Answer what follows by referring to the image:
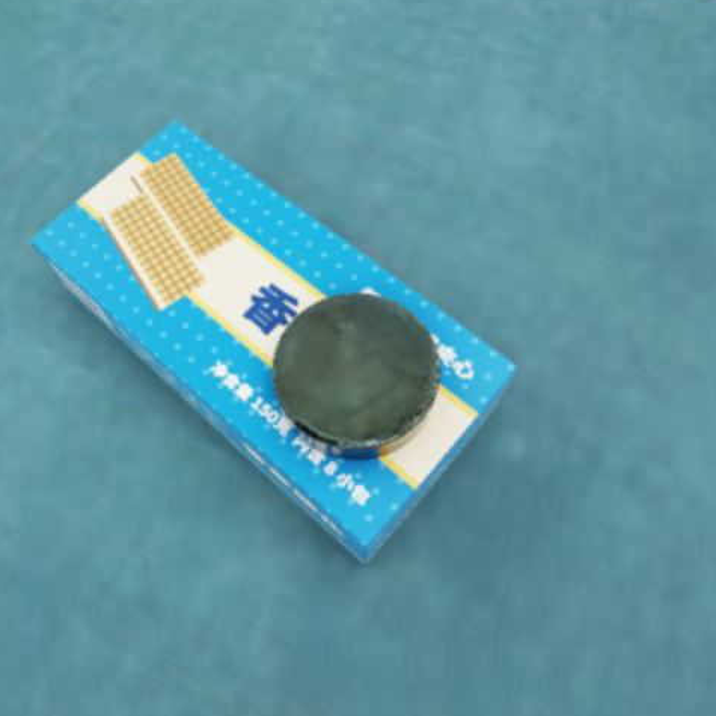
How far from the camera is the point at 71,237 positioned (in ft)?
1.001

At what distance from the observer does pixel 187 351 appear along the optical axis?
0.283 metres

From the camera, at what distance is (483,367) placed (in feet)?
0.917

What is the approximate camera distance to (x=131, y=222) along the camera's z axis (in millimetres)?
308

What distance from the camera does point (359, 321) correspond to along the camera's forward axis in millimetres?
269

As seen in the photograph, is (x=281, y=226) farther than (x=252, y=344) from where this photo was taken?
Yes

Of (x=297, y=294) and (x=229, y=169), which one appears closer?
(x=297, y=294)

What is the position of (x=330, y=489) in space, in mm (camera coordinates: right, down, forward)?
(-11, 50, 260)

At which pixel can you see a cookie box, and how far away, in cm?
(149, 243), 30.4 cm

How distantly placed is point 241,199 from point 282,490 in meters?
0.136

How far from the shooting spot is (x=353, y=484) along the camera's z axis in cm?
26.1

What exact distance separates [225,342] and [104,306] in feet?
0.190

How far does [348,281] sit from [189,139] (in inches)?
4.47

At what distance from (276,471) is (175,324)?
0.076 metres

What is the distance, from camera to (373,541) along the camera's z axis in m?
0.257

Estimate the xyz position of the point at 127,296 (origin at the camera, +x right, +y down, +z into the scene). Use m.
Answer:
(-0.103, -0.027, 0.293)

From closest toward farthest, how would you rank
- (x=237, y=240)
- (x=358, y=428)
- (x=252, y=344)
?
(x=358, y=428) → (x=252, y=344) → (x=237, y=240)

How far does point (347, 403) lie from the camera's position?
0.256m
